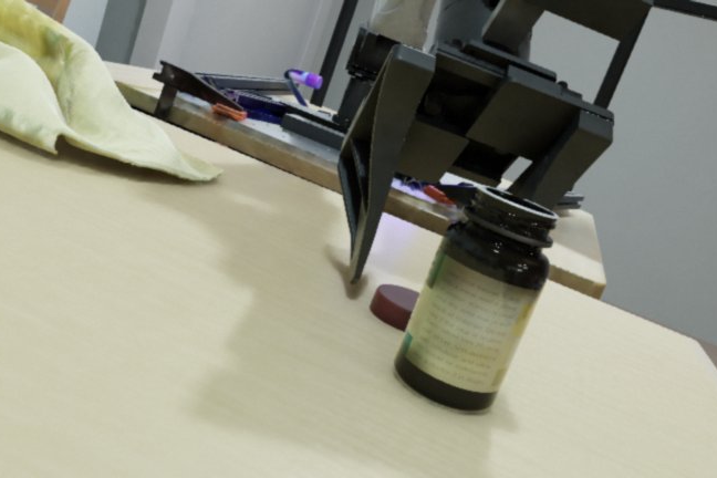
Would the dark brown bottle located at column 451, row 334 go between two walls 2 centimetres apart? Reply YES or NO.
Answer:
NO.
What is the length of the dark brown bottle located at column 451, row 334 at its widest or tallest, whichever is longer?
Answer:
Roughly 8.9 centimetres at its longest.
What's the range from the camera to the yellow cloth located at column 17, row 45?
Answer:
Estimated at 51.3 centimetres.
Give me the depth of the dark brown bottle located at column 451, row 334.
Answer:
About 28.5 centimetres from the camera.
